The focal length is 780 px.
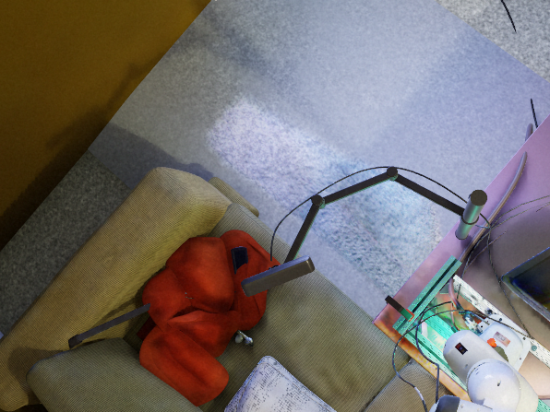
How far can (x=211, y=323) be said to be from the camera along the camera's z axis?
2672mm

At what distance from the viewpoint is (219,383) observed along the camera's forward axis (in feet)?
8.799

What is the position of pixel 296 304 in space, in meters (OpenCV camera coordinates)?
(0.073, 0.336, 2.707)

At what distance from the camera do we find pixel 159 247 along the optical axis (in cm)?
253.6

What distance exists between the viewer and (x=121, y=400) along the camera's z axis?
8.009 feet

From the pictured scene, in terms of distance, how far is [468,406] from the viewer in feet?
5.307

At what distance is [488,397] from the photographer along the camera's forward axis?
5.394 ft

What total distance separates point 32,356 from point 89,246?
1.279 ft

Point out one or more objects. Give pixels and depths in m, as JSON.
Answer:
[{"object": "cushion", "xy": [97, 400], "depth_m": 2.389}, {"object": "red fleece", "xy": [187, 346], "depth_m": 2.632}]

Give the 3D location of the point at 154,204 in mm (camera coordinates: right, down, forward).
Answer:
(-389, -7, 2525)

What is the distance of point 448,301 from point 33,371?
1251 mm

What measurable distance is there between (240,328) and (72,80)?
1.112 metres

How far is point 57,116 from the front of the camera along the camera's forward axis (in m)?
2.997

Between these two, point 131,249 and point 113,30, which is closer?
point 131,249

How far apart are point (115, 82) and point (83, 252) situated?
90.2 centimetres

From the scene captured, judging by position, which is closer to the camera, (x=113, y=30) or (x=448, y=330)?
(x=448, y=330)

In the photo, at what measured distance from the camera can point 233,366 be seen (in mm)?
2739

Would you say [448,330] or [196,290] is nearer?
[448,330]
